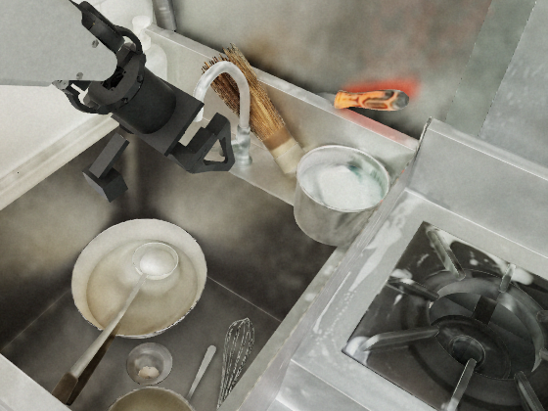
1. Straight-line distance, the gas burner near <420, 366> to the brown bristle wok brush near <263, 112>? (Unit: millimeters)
514
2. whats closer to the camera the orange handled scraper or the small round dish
orange handled scraper
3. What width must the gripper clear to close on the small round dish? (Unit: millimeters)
92
